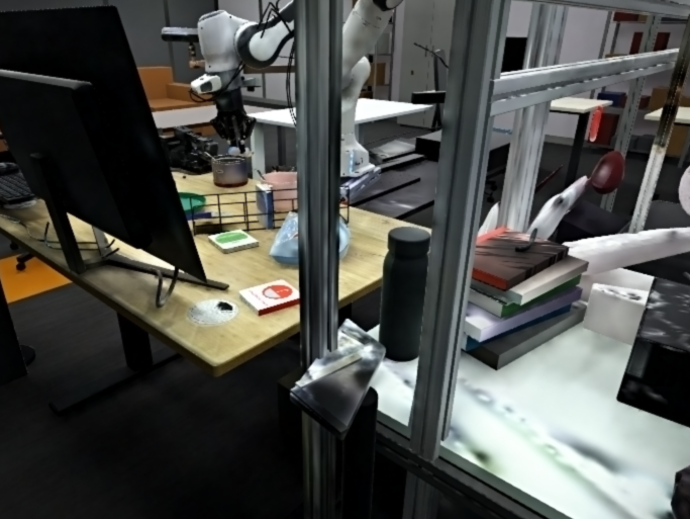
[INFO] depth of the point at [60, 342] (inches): 84.2
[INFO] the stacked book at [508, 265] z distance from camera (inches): 34.0
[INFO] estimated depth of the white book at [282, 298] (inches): 37.3
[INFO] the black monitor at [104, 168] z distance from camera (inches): 31.6
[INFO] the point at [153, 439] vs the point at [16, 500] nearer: point at [16, 500]
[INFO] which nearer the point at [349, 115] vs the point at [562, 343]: point at [562, 343]
